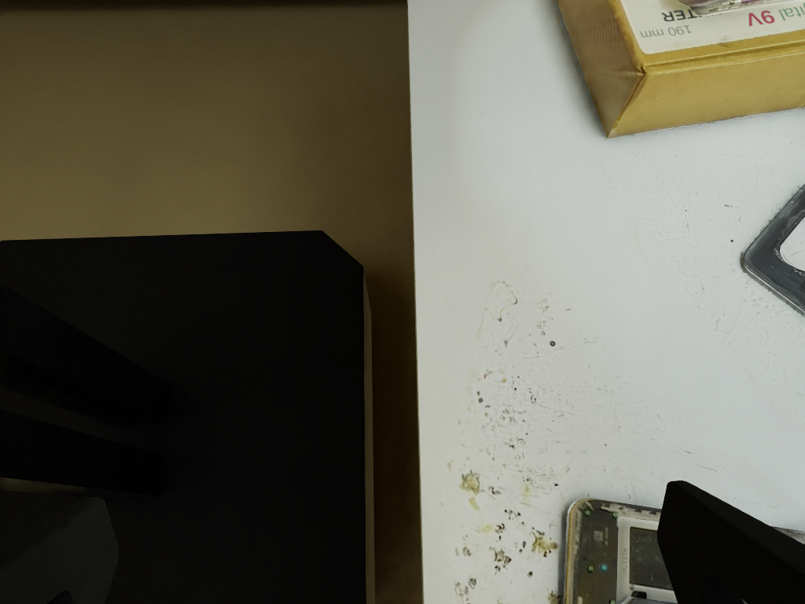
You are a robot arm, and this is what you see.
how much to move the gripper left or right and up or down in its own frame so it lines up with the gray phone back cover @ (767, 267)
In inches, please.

right 8.3 inches, then down 1.4 inches

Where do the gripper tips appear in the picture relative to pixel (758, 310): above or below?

below

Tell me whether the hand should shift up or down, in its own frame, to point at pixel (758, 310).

down

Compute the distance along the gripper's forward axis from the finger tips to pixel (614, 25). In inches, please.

10.8 inches

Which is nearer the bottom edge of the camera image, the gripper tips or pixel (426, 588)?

pixel (426, 588)

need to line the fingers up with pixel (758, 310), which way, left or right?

right

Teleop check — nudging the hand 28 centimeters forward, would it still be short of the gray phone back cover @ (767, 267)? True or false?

false

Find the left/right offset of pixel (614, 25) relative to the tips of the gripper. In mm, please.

right 125 millimeters

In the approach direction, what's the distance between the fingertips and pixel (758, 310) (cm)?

20.3 centimeters

